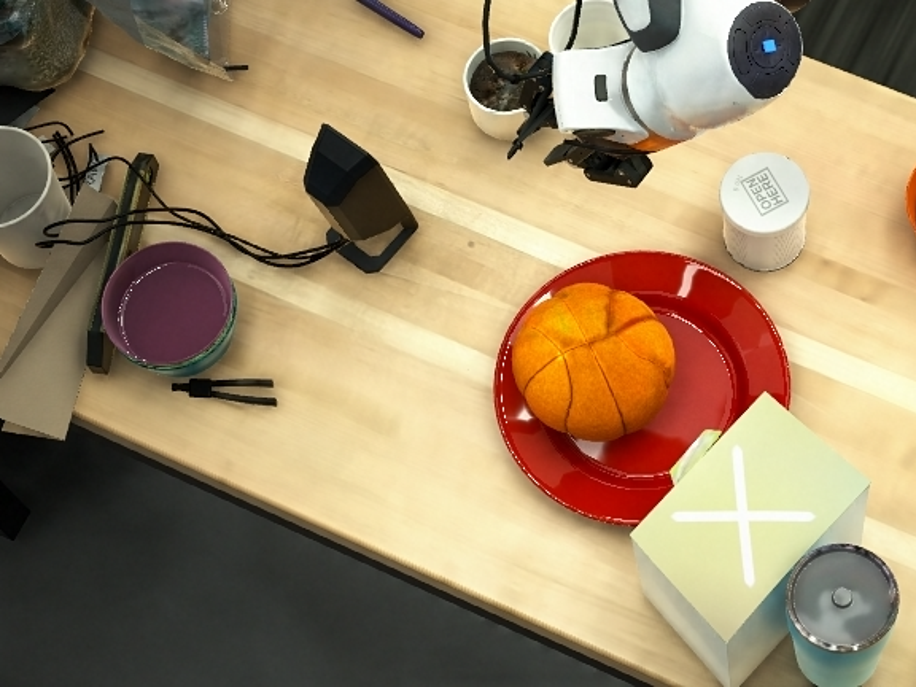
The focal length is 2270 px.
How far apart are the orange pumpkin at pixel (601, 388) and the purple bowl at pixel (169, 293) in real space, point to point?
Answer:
roughly 1.4 ft
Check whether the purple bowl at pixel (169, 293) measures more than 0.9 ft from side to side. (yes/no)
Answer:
no
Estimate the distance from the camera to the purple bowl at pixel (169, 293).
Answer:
roughly 6.7 ft
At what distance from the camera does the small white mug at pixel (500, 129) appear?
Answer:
roughly 6.9 ft
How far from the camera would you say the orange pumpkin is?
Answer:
roughly 6.3 ft
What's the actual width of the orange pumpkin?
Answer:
roughly 0.5 ft
